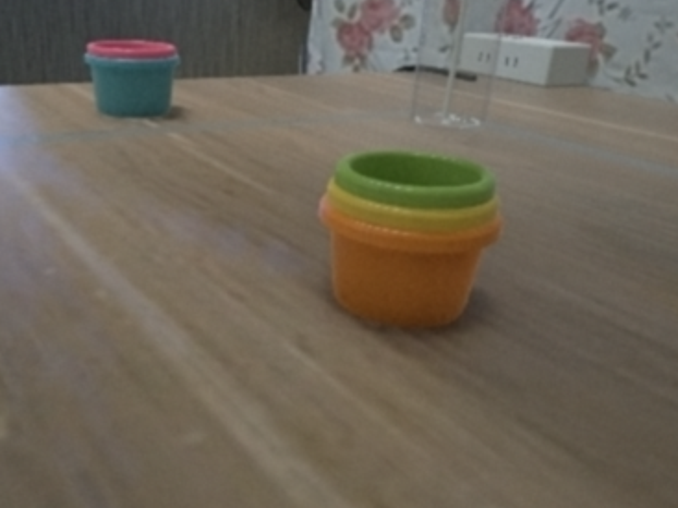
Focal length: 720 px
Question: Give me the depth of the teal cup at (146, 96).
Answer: 481 mm

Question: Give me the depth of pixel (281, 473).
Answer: 151 mm

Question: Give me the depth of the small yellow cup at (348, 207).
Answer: 211 mm

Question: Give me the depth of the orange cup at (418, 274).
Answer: 212 mm

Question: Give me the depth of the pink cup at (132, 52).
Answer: 464 mm

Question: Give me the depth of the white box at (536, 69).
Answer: 755 mm

